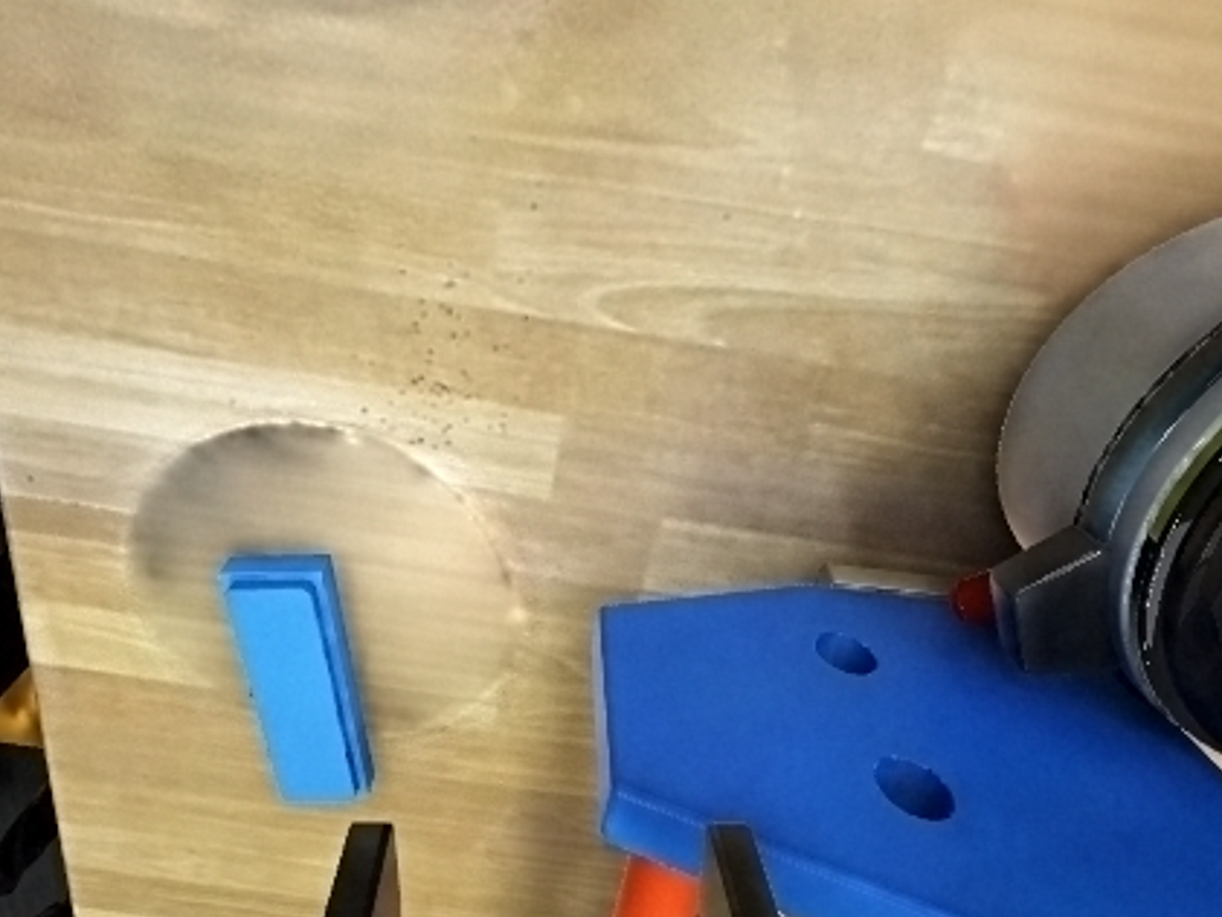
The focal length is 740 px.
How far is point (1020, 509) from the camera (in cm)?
19.2
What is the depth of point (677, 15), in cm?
16.3
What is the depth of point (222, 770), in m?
0.272
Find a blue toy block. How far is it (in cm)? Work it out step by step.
Position in the image: (306, 631)
Edges: (249, 688), (353, 667)
Size in pixels = sqrt((353 - 249)**2 + (688 - 667)**2) = 106 px
Actual size ~ 3.2 cm
Distance from the camera = focal length * actual size / size in pixels = 740 * 3.2 / 106 = 22.3 cm
